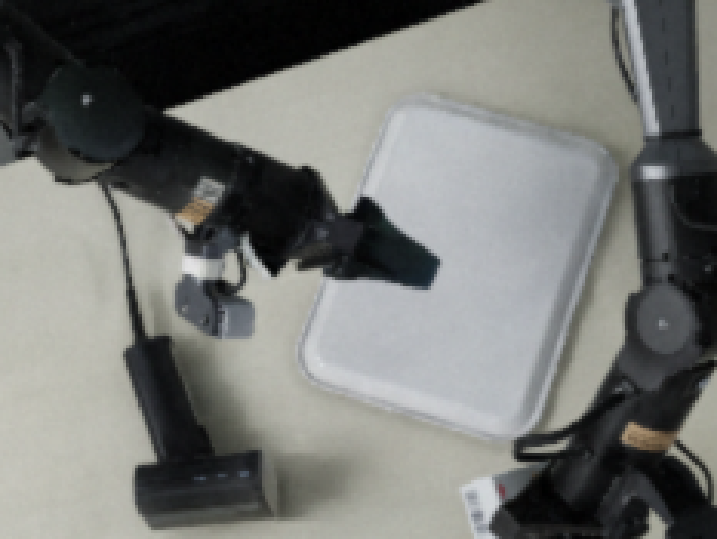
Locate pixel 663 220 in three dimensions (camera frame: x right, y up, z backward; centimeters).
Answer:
(18.1, 2.9, -97.0)

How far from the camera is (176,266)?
4.369ft

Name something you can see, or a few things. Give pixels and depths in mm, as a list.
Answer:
- black barcode scanner [186, 469]: 1205 mm

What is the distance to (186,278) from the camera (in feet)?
3.537

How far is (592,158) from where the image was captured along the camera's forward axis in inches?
51.74

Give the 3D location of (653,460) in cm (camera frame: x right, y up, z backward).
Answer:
(18.3, -11.8, -102.0)

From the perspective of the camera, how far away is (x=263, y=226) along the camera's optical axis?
105.5 cm

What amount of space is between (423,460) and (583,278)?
0.617ft

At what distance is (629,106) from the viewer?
134.3 centimetres

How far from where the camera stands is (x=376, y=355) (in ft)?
4.176

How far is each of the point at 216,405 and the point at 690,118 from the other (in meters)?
0.476

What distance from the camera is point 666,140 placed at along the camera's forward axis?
97.8cm

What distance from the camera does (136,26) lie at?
1427 millimetres
